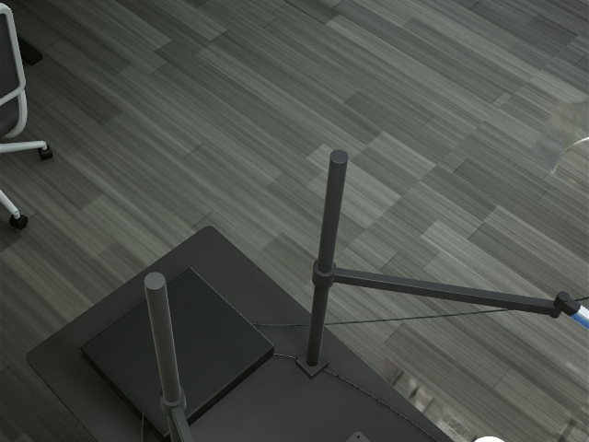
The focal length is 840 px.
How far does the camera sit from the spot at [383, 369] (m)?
about 3.1 m
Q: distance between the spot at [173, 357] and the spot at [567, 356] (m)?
about 2.1 m
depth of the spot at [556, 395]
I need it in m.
about 3.1 m
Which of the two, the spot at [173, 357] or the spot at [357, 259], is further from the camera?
the spot at [357, 259]
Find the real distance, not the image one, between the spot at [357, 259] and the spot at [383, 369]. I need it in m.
about 0.5 m
